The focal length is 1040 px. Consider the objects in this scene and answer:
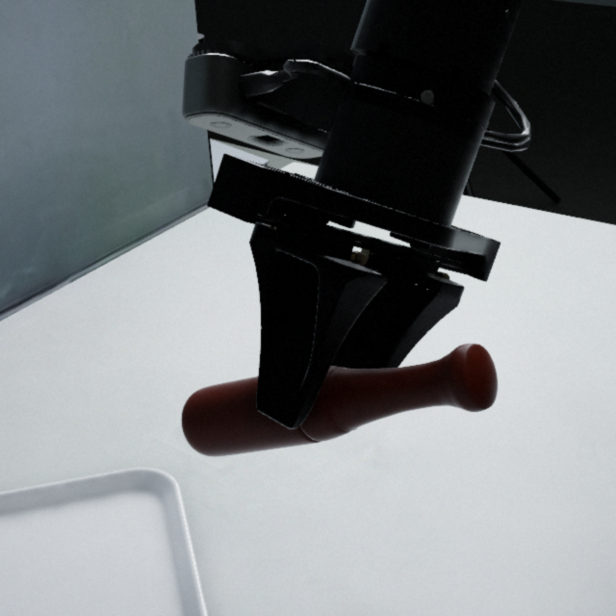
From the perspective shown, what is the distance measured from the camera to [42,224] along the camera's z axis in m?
1.017

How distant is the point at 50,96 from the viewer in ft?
3.241

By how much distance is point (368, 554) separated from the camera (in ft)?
1.846

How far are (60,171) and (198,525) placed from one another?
1.747ft

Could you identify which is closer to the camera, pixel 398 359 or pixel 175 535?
pixel 398 359

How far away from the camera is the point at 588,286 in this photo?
2.683 ft

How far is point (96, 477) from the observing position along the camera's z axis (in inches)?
24.05

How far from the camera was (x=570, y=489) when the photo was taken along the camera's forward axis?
0.603m

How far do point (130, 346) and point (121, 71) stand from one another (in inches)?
15.70

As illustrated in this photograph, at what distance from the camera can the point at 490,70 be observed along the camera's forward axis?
1.279 feet

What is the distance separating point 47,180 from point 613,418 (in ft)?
1.963

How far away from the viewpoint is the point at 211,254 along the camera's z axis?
2.957ft

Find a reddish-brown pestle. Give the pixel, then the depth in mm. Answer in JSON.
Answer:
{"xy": [222, 425], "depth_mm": 431}

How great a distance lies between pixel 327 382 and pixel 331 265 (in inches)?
2.20

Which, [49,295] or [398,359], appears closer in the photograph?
[398,359]

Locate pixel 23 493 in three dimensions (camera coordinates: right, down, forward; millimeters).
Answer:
(-165, 107, 603)

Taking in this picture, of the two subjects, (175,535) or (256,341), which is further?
(256,341)

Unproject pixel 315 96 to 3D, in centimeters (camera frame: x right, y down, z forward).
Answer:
(0.3, -8.3, 41.0)
